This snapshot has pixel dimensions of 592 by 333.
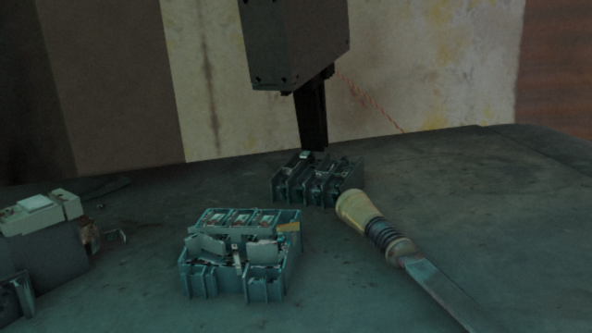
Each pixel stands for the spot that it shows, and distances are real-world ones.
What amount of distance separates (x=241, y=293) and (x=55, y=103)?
1.913ft

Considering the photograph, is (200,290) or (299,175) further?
(299,175)

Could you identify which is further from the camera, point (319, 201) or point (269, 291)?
point (319, 201)

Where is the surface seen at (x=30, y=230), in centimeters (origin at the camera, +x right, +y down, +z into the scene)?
(-20.7, 5.0, 36.3)

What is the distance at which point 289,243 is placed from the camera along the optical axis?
1.204 ft

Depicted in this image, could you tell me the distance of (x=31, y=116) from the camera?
0.74 metres

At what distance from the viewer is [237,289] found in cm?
36.2

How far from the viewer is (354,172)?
1.647 ft

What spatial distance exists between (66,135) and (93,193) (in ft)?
0.96

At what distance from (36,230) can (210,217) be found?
0.447 ft

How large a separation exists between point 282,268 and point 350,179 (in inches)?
6.72

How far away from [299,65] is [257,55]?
38 mm

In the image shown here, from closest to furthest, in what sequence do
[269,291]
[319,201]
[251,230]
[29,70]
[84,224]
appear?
[269,291] < [251,230] < [84,224] < [319,201] < [29,70]

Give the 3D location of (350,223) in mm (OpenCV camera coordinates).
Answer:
(51, 53, 433)

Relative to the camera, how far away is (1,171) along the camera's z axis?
74.8 cm

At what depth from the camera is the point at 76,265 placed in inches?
15.66

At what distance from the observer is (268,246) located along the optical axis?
356 millimetres

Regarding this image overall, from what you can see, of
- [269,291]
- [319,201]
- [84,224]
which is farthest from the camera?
[319,201]

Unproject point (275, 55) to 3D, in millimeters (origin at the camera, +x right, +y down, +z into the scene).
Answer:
(-18, -97, 402)

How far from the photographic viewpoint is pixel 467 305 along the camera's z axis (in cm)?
31.1

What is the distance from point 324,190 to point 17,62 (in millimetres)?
539

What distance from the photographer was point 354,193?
0.44 meters
